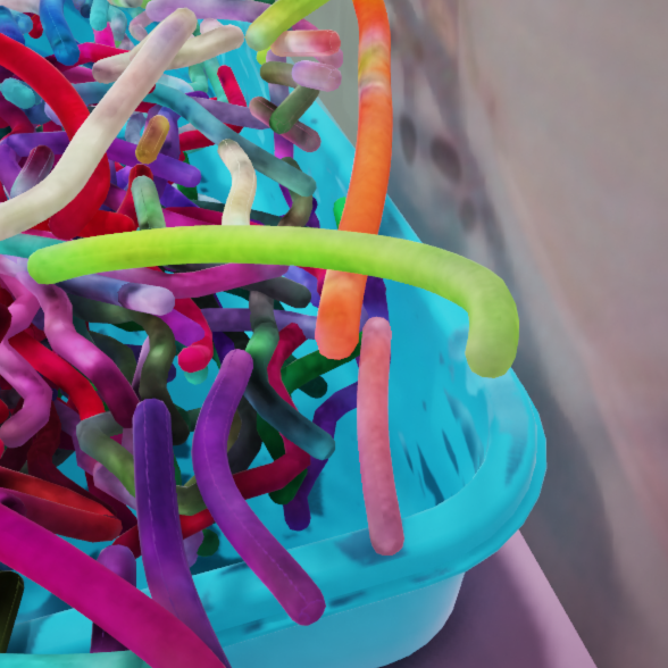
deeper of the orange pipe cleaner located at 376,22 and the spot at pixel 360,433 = The orange pipe cleaner located at 376,22.
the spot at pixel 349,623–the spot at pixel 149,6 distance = 18.9 centimetres.
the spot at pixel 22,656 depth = 13.0 centimetres.
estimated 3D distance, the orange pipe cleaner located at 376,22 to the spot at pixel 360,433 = 12.9 centimetres.
